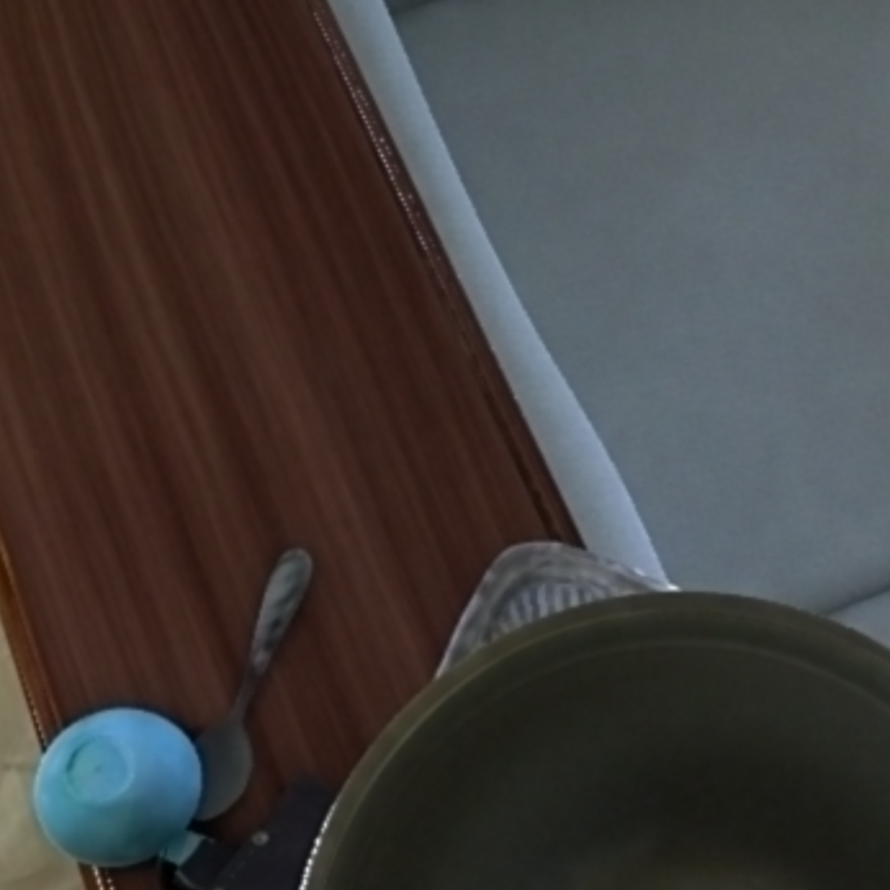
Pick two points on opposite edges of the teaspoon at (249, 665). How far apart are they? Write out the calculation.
Physical size ≈ 13.3 cm
Edges: (202, 820), (284, 553)
Size in the image = √((284 − 202)² + (820 − 553)²) = 279 px
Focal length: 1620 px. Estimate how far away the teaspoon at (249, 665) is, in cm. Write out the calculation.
Distance from the camera = focal length × physical size / size in the image = 1620 × 13.3 / 279 = 77.2 cm
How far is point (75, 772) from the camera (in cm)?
72.0
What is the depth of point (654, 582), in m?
0.735
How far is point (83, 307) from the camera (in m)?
0.851
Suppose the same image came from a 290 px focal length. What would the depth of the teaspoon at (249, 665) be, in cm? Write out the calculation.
Distance from the camera = focal length × physical size / size in the image = 290 × 13.3 / 279 = 13.8 cm
